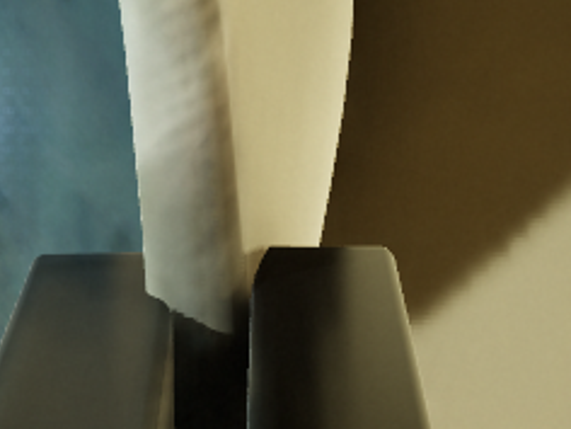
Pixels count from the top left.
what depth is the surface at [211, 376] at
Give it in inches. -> 3.3 in.
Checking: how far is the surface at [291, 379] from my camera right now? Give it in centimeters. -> Somewhere near 7.3 cm.
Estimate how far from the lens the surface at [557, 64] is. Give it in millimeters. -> Somewhere near 124 mm.
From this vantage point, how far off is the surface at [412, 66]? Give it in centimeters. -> About 13.4 cm.
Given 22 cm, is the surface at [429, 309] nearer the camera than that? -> yes
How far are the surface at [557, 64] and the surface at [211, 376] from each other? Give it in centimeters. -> It comes to 4.9 cm.
